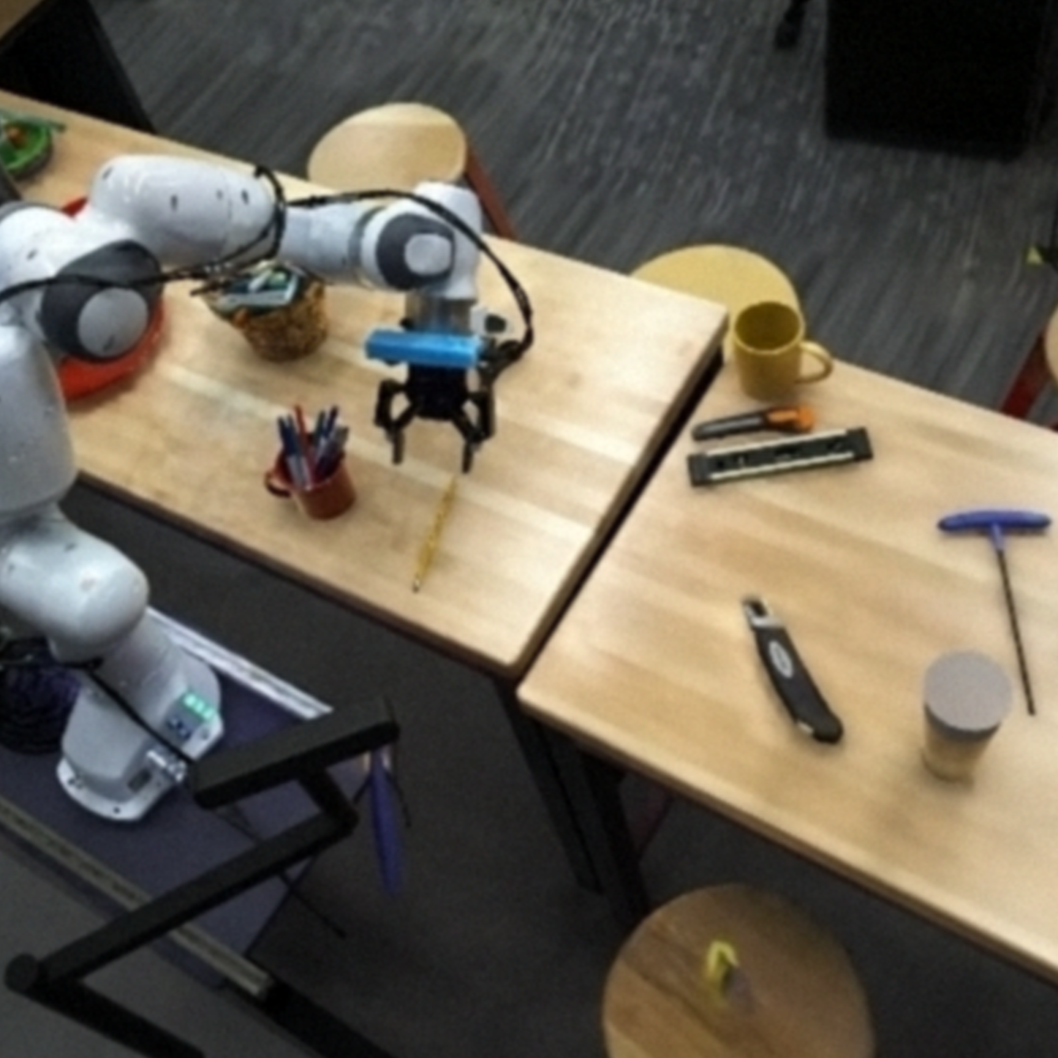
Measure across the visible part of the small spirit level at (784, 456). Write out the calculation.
Physical size ≈ 22.0 cm
Opposite edges: (688, 472), (870, 443)
Size in the image = √((870 - 688)² + (472 - 443)²) = 184 px
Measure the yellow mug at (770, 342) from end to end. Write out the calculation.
Physical size ≈ 12.3 cm
Opposite edges: (752, 302), (793, 390)
Size in the image = √((793 - 752)² + (390 - 302)²) = 97 px
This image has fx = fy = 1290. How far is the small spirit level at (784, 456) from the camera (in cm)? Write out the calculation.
Depth = focal length × physical size / size in the image = 1290 × 22.0 / 184 = 154.2 cm
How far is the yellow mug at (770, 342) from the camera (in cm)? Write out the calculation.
Depth = focal length × physical size / size in the image = 1290 × 12.3 / 97 = 163.6 cm
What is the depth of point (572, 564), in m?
1.555
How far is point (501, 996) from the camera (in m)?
2.194
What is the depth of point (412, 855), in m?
2.363
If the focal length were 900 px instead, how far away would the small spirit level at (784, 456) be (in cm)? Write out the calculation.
Depth = focal length × physical size / size in the image = 900 × 22.0 / 184 = 107.6 cm
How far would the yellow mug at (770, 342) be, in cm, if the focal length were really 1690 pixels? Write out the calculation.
Depth = focal length × physical size / size in the image = 1690 × 12.3 / 97 = 214.3 cm
